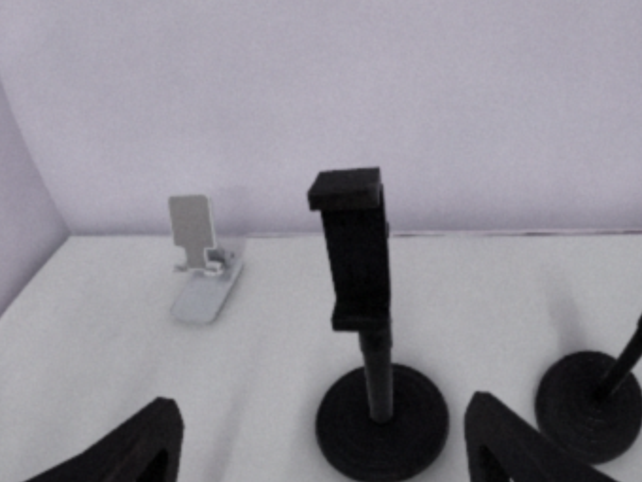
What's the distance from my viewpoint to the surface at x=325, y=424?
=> Approximately 0.271 metres
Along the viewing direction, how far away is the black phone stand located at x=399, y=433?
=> Approximately 0.250 metres
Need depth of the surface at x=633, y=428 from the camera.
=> Approximately 0.191 metres
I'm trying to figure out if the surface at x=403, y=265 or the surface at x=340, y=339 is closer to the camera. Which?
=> The surface at x=340, y=339
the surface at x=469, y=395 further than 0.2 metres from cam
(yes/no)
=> Yes
